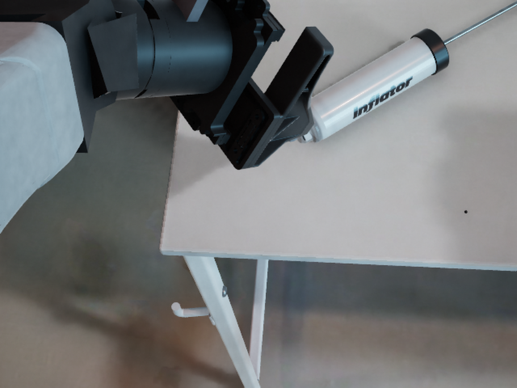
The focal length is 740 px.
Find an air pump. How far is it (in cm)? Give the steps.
Location: (405, 73)
Opposite edges: (390, 50), (411, 85)
Size in pixels = sqrt((411 - 390)^2 + (85 - 50)^2) = 41 px
Actual size ≈ 3.4 cm
Distance = focal length * actual size / size in pixels = 740 * 3.4 / 41 = 61.4 cm
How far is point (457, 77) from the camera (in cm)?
63.1
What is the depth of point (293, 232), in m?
0.585
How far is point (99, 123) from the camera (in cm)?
154.5
